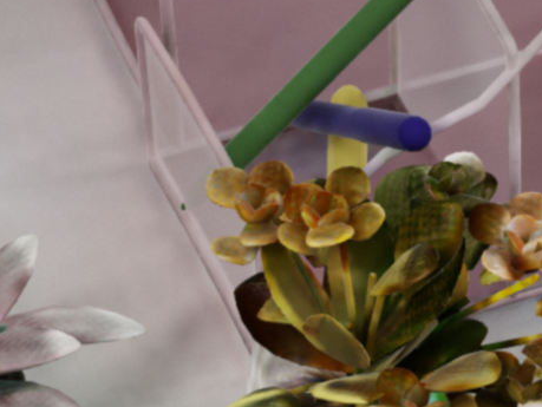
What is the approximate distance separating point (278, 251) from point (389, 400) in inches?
2.43

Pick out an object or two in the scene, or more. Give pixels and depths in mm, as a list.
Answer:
- blue pen (341, 123): 1265 mm
- orange flower plant (374, 389): 1142 mm

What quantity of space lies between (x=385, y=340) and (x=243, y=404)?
0.189 feet

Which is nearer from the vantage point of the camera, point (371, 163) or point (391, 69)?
point (371, 163)

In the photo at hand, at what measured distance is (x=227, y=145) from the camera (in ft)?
4.26

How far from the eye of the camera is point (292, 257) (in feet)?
3.87

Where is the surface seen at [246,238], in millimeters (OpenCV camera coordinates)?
(-7, 9, 1169)

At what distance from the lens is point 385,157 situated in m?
1.23

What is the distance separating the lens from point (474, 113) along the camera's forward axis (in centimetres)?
122.7

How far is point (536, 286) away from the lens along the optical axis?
50.85 inches

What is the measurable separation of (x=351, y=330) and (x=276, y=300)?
0.02 meters

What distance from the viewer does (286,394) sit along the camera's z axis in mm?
1153

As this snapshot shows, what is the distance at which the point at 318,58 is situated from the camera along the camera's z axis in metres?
1.27

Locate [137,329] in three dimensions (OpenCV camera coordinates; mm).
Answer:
(-37, 35, 1197)

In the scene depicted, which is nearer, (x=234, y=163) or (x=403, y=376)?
(x=403, y=376)

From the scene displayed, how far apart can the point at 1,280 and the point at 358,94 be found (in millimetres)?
171

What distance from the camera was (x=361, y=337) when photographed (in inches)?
47.09
